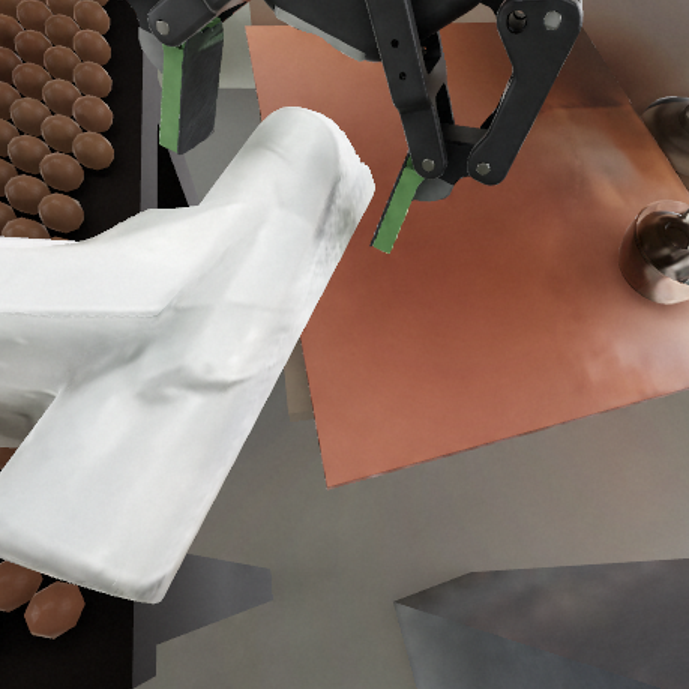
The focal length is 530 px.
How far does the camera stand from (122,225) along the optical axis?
7.15 inches

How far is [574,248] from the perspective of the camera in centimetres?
58.4

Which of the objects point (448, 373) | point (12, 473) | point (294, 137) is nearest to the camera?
point (12, 473)

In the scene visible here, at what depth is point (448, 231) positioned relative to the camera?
588 millimetres

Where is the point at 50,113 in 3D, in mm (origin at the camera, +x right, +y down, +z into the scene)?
(-153, -124, 313)

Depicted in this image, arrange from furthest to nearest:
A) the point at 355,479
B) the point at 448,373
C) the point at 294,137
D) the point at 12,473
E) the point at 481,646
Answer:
the point at 448,373, the point at 355,479, the point at 481,646, the point at 294,137, the point at 12,473

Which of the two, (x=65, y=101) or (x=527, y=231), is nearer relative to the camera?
(x=65, y=101)

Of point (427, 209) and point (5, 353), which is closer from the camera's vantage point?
point (5, 353)

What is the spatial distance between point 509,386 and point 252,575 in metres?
0.380

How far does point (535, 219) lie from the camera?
0.599 metres

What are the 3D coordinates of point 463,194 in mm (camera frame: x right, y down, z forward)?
(145, -179, 610)

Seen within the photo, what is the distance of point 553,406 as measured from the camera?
507 mm

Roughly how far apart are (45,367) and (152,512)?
0.058 m

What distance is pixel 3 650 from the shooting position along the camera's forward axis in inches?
8.62

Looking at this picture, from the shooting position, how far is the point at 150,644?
0.239 meters

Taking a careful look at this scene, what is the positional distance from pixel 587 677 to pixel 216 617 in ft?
1.002

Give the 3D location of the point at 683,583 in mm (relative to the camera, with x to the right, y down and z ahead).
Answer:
(182, 128, 257)

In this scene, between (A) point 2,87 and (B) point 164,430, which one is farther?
(A) point 2,87

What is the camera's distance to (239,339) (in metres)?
0.177

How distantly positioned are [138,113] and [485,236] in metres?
0.383

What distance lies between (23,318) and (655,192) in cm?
70.0

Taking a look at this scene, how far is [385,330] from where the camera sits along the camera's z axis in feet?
1.760

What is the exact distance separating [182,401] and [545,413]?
424mm
